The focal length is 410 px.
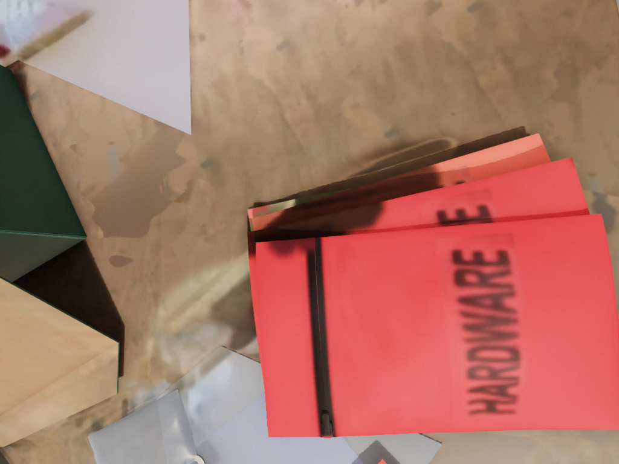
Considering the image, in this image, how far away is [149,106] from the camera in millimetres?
323

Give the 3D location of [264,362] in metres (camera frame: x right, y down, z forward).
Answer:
(-0.027, 0.079, 0.249)

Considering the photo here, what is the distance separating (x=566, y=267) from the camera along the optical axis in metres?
0.226

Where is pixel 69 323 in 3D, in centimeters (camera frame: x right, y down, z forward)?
(-15.8, 6.0, 27.1)

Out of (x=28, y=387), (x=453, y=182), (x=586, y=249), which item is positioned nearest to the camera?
(x=586, y=249)

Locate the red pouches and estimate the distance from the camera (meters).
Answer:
[483,310], 0.226 meters

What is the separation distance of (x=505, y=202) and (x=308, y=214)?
12.5 cm

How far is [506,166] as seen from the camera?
26.6cm

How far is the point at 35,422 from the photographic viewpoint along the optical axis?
0.307 metres

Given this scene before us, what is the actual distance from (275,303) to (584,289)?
172 mm

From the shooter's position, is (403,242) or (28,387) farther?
(28,387)

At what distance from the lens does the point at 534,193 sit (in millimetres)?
244

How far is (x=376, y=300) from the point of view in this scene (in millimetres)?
238

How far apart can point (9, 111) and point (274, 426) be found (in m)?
0.301

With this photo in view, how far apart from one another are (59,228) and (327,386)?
0.725ft

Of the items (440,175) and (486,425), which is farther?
(440,175)

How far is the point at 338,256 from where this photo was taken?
0.812ft

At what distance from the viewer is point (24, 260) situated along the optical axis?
0.997 ft
